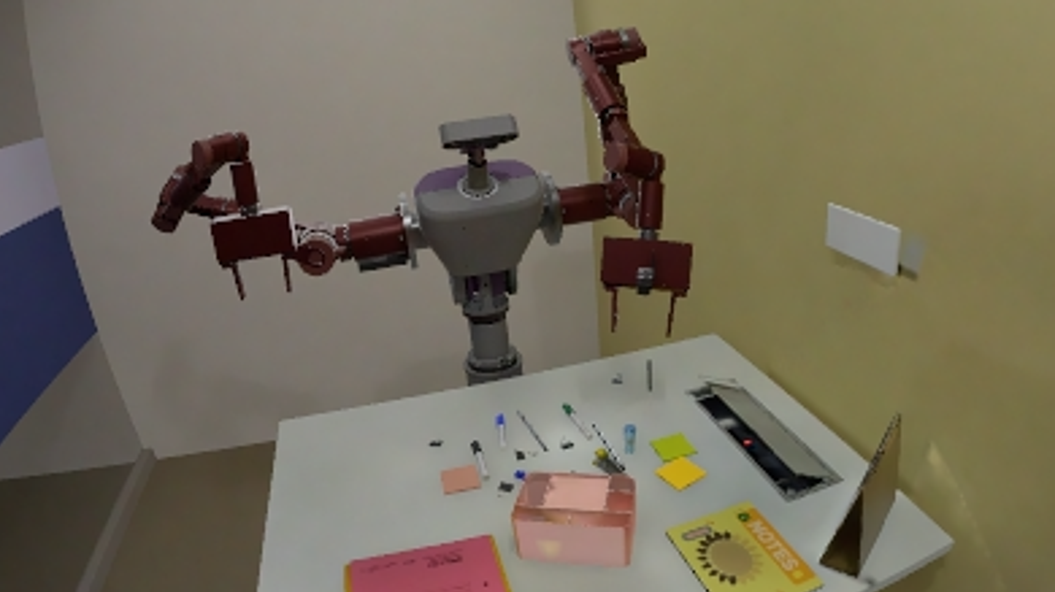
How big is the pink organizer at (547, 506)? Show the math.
Actual size ≈ 20.8 cm
Opposite edges: (511, 516), (635, 521)
Size in pixels = √((635 − 511)² + (521 − 516)²) = 124 px
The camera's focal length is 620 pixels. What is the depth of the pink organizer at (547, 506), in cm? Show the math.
Depth = focal length × actual size / size in pixels = 620 × 20.8 / 124 = 104.0 cm
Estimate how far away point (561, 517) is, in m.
0.982
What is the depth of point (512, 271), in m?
1.496
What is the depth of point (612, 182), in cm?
147.1
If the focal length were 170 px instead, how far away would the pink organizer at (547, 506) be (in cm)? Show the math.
Depth = focal length × actual size / size in pixels = 170 × 20.8 / 124 = 28.5 cm
